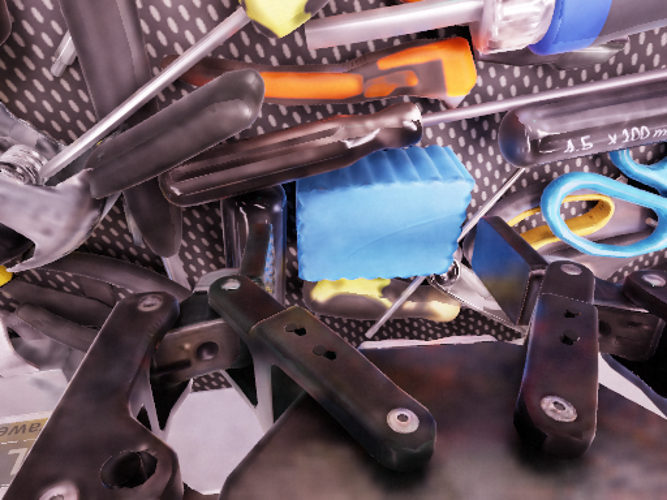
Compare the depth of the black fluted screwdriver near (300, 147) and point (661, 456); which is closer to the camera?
point (661, 456)

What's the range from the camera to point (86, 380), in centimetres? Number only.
8.1

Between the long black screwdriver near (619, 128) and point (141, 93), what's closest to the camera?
point (141, 93)

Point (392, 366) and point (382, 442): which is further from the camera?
point (392, 366)

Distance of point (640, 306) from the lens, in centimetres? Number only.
11.1

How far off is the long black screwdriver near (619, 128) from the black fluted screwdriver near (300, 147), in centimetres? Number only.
11.1

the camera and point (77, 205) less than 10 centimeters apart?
No

